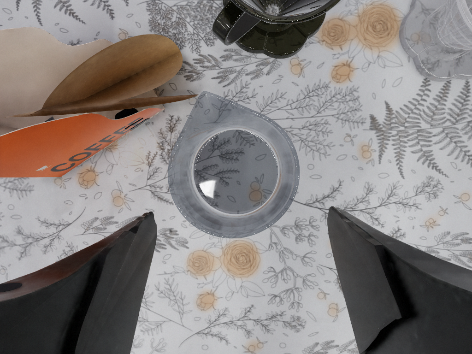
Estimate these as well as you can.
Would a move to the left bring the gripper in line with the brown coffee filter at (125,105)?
yes
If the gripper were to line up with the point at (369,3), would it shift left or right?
right
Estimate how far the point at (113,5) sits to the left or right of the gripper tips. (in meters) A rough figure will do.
0.12 meters left.
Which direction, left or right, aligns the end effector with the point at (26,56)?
For the point at (26,56), it's left.
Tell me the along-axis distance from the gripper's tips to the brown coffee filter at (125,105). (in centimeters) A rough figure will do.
Close to 11 centimeters.
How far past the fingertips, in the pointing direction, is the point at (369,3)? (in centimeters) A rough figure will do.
Roughly 23 centimeters.
